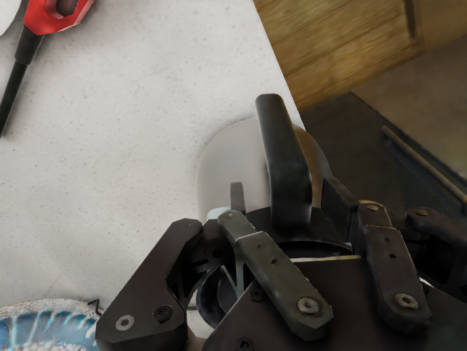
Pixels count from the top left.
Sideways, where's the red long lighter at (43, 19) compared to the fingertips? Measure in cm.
Left by 18.4 centimetres

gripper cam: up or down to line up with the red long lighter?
Up

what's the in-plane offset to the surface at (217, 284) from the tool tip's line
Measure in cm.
Left by 4.2 centimetres and down by 9.8 centimetres

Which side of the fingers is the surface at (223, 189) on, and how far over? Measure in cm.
Left by 3.6 centimetres

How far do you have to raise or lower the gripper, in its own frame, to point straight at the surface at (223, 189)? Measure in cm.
Down by 2.3 centimetres

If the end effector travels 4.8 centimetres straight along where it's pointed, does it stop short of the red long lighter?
Yes

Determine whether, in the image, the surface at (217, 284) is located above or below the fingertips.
Below

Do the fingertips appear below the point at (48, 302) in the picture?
No

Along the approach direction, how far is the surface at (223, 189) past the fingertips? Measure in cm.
About 5.4 centimetres

